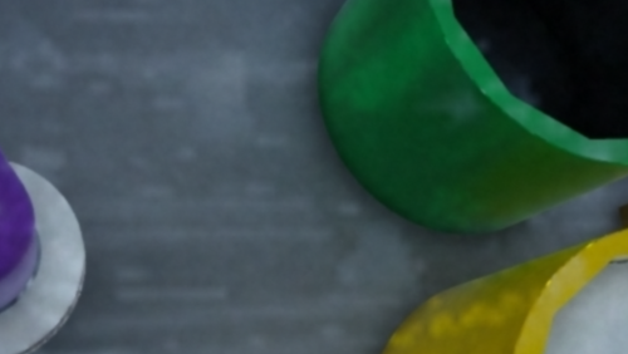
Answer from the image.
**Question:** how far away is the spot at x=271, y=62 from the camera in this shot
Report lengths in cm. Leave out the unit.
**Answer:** 23.7

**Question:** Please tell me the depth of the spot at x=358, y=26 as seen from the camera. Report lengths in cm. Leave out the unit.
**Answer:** 20.7

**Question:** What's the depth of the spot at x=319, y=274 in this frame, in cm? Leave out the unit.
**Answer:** 22.3

